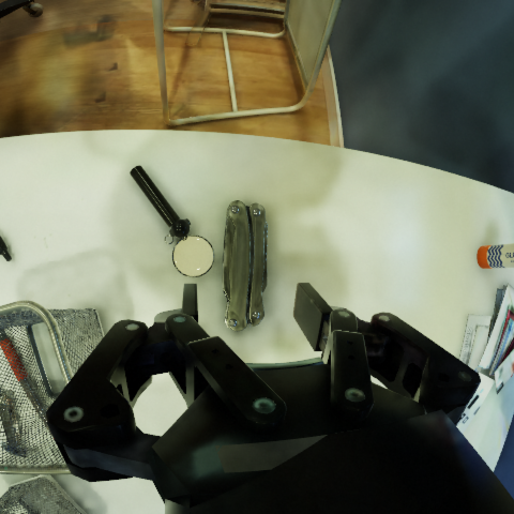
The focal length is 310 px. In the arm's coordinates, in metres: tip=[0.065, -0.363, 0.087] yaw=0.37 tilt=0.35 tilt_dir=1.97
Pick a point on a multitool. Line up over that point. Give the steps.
Multitool: at (247, 258)
Where the gripper would land: (233, 290)
Error right in the image ≈ 0.011 m
Error up in the image ≈ 0.024 m
Image right, in the arm's axes = (cos(yaw), sin(yaw)) = (cos(0.37), sin(0.37)) = (0.932, 0.362)
Image up, in the arm's axes = (-sin(yaw), cos(yaw)) = (-0.362, 0.932)
Move = error right · image right + error up · image up = 0.011 · (0.932, 0.362) + 0.024 · (-0.362, 0.932) = (0.002, 0.026) m
Target = tip + move = (0.065, -0.363) + (0.002, 0.026) = (0.067, -0.337) m
Length of the move = √(0.002² + 0.026²) = 0.026 m
Lined up before moving (within 0.02 m)? 0.026 ≥ 0.02, so no
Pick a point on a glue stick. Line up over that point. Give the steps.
Glue stick: at (511, 259)
Where the gripper would land: (233, 290)
Error right in the image ≈ 0.290 m
Error up in the image ≈ 0.024 m
Image right, in the arm's axes = (cos(yaw), sin(yaw)) = (cos(0.37), sin(0.37)) = (0.932, 0.362)
Image up, in the arm's axes = (-sin(yaw), cos(yaw)) = (-0.362, 0.932)
Move = error right · image right + error up · image up = 0.290 · (0.932, 0.362) + 0.024 · (-0.362, 0.932) = (0.262, 0.127) m
Target = tip + move = (0.065, -0.363) + (0.262, 0.127) = (0.327, -0.236) m
Length of the move = √(0.262² + 0.127²) = 0.291 m
Lined up before moving (within 0.02 m)? 0.291 ≥ 0.02, so no
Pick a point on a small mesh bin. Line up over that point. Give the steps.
Small mesh bin: at (49, 346)
Where the gripper would land: (233, 290)
Error right in the image ≈ -0.154 m
Error up in the image ≈ -0.052 m
Image right, in the arm's axes = (cos(yaw), sin(yaw)) = (cos(0.37), sin(0.37)) = (0.932, 0.362)
Image up, in the arm's axes = (-sin(yaw), cos(yaw)) = (-0.362, 0.932)
Move = error right · image right + error up · image up = -0.154 · (0.932, 0.362) + (-0.052) · (-0.362, 0.932) = (-0.125, -0.104) m
Target = tip + move = (0.065, -0.363) + (-0.125, -0.104) = (-0.060, -0.467) m
Length of the move = √((-0.125)² + (-0.104)²) = 0.163 m
Lined up before moving (within 0.02 m)? 0.163 ≥ 0.02, so no
